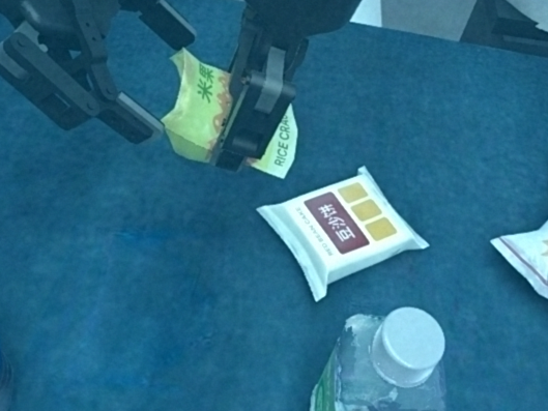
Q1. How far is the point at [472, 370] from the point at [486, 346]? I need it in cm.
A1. About 2.5 cm

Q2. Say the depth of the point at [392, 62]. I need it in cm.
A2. About 66.9 cm

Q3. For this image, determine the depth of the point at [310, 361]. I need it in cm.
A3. About 46.7 cm

